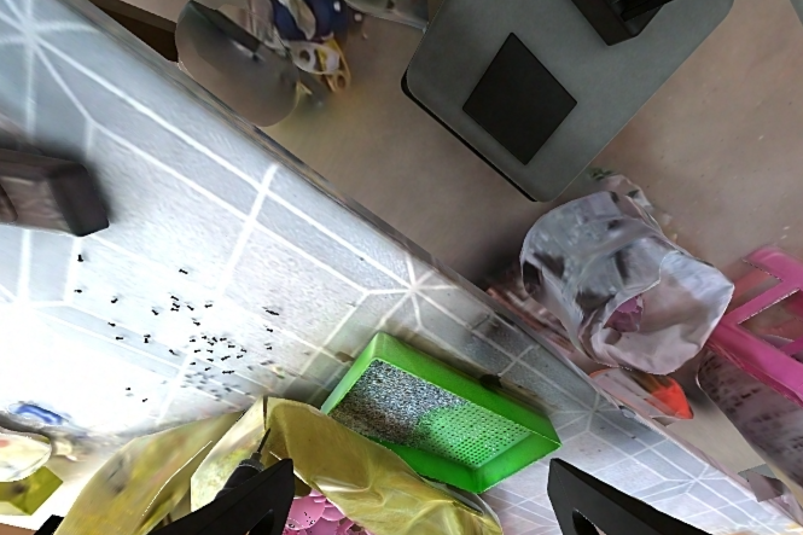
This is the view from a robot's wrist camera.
[request] Does the TCP fall short of point (45, 271) after 400 millimeters along its heading?
[1] No
[2] Yes
[reply] [1] No
[request] How should I move — left/right, up/down — so the gripper aims at the dark brown case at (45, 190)?
[1] right by 236 millimeters; up by 113 millimeters
[2] left by 236 millimeters; up by 113 millimeters
[3] right by 236 millimeters; down by 113 millimeters
[4] left by 236 millimeters; down by 113 millimeters
[reply] [2] left by 236 millimeters; up by 113 millimeters
[request] What is the distance between the camera and the green tray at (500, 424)?
[1] 343 millimeters
[2] 530 millimeters
[3] 223 millimeters
[reply] [1] 343 millimeters
